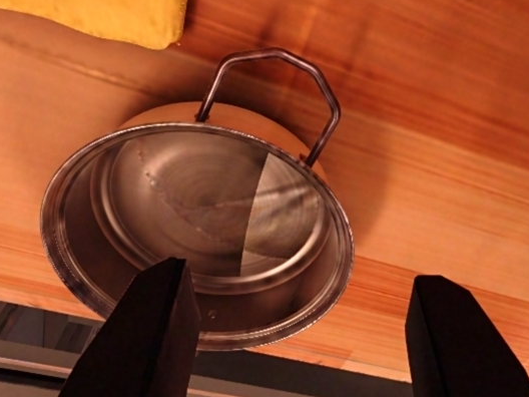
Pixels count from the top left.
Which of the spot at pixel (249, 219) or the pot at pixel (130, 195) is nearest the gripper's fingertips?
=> spot at pixel (249, 219)
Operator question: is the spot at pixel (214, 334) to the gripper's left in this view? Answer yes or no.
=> Yes
